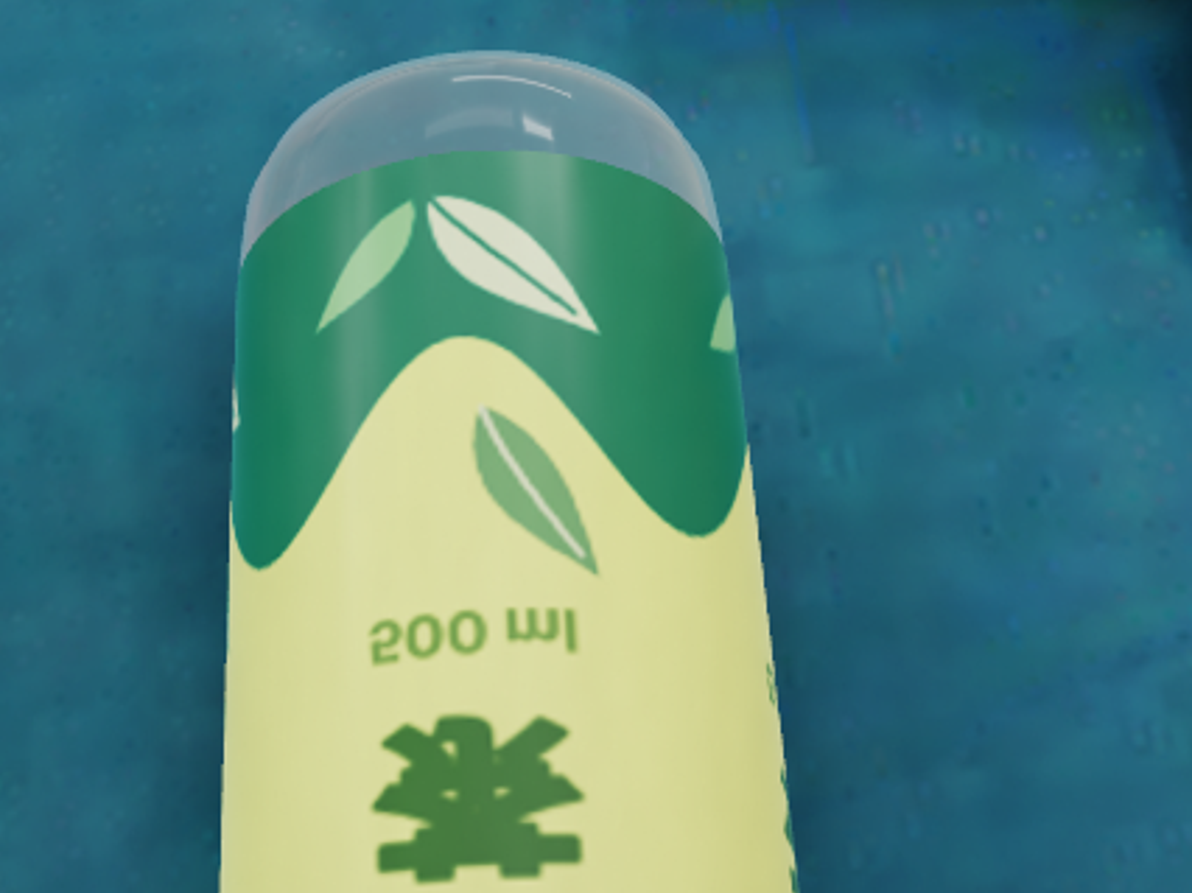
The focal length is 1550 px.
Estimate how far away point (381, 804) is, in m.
0.156
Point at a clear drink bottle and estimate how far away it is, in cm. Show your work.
Position in the image: (516, 586)
Edge pixels: (226, 642), (768, 642)
Span in pixels = 768 - 226 = 542 px
Actual span ≈ 6.2 cm
Distance from the camera = focal length · actual span / span in pixels = 1550 · 6.2 / 542 = 17.7 cm
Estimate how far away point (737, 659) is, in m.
0.170
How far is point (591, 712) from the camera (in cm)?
15.7
